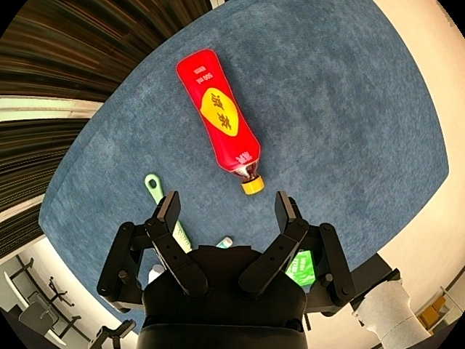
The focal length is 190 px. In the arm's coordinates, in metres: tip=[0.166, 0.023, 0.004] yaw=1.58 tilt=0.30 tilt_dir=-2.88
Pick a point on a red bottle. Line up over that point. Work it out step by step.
Red bottle: at (205, 63)
Going straight down, the gripper lands at: (234, 173)
Gap right in the picture: about -0.039 m
Gap up in the picture: about 0.153 m
Picture right, in the arm's axes = (cos(yaw), sin(yaw)) = (cos(1.58), sin(1.58)) = (-0.009, 1.000)
Picture up, in the arm's axes = (-sin(yaw), cos(yaw)) = (-1.000, -0.009)
Move = gap right * picture right + gap up * picture up = -0.039 * (-0.009, 1.000) + 0.153 * (-1.000, -0.009) = (-0.153, -0.040) m
Target = tip + move = (0.166, 0.023) + (-0.153, -0.040) = (0.013, -0.017) m
Distance to move = sqrt((-0.153)^2 + (-0.040)^2) = 0.158 m
Lined up already (within 0.02 m)? 0.158 >= 0.02, so no
